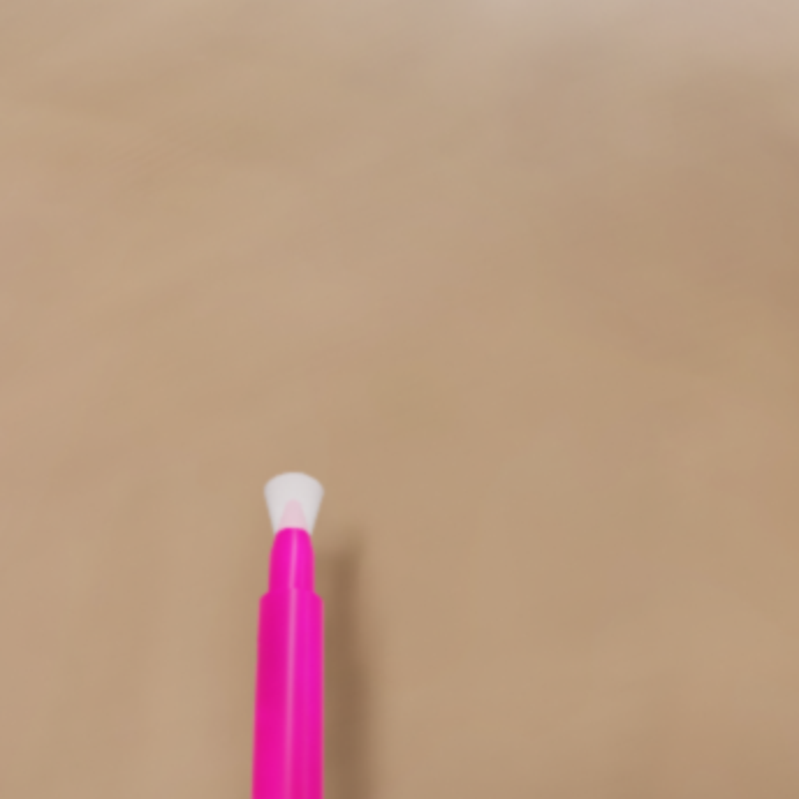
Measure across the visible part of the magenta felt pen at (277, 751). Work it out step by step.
True span ≈ 1.5 cm
Edge pixels: (253, 751), (323, 751)
Span in pixels = 323 − 253 = 70 px
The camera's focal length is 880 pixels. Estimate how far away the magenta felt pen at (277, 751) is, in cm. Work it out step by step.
Depth = focal length × true span ÷ span in pixels = 880 × 1.5 ÷ 70 = 18.9 cm
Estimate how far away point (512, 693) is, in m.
0.240
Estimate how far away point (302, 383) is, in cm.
29.8
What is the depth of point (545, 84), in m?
0.408
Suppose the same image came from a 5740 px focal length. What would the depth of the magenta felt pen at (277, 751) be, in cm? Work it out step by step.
Depth = focal length × true span ÷ span in pixels = 5740 × 1.5 ÷ 70 = 123.0 cm
